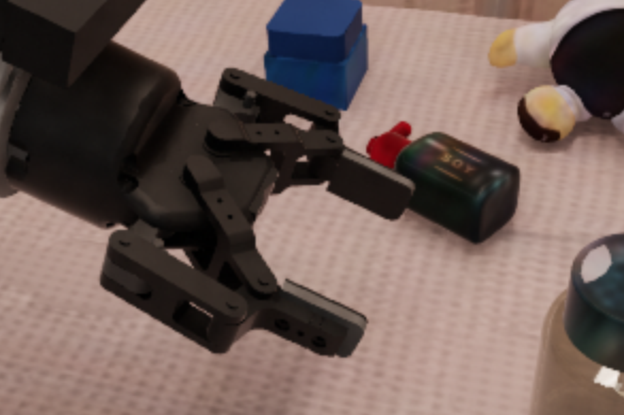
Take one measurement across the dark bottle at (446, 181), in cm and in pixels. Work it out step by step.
True size ≈ 8.1 cm
Edge pixels: (396, 159), (514, 213)
Apparent size = √((514 - 396)² + (213 - 159)²) = 130 px
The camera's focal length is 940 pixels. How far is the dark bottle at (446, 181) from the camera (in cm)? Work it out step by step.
Distance = focal length · true size / apparent size = 940 · 8.1 / 130 = 58.6 cm
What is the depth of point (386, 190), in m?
0.43
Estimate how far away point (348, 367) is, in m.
0.51
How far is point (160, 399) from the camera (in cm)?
50.4
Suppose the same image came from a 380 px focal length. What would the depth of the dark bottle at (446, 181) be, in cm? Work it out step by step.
Distance = focal length · true size / apparent size = 380 · 8.1 / 130 = 23.7 cm
